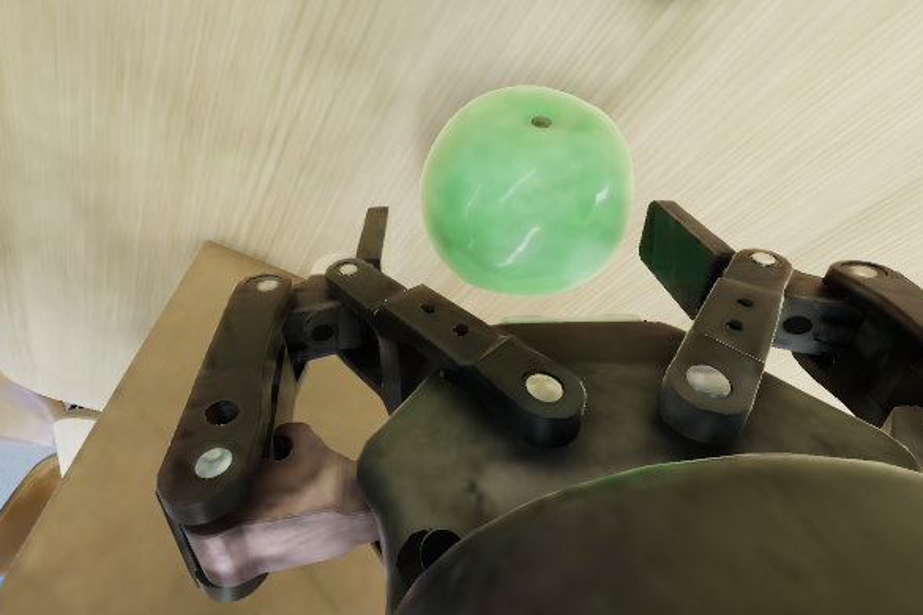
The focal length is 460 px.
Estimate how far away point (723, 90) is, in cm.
18.3
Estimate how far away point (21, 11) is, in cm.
18.2
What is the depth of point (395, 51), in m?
0.182
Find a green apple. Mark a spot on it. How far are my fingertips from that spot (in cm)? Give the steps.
Where the fingertips would meet: pixel (510, 213), depth ~ 16.9 cm
Green apple: pixel (519, 188), depth ~ 13.9 cm
Ahead = object depth - fingertip depth = 13.9 - 16.9 = -3.0 cm
Right of the fingertips ~ -0.3 cm
Down from the fingertips ~ -0.5 cm
Straight-line distance = sqrt(ahead**2 + right**2 + down**2) = sqrt((-3.0)**2 + (-0.3)**2 + (-0.5)**2) = 3.1 cm
